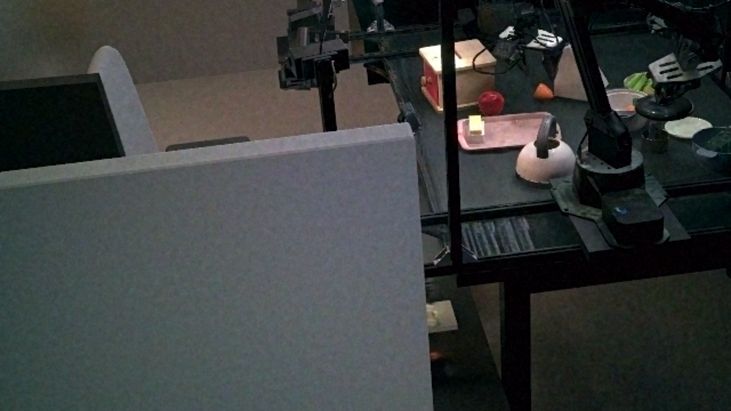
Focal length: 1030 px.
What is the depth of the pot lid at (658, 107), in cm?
202.4
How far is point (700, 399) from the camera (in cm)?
261.6
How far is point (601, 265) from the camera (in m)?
1.870
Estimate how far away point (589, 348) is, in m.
2.824
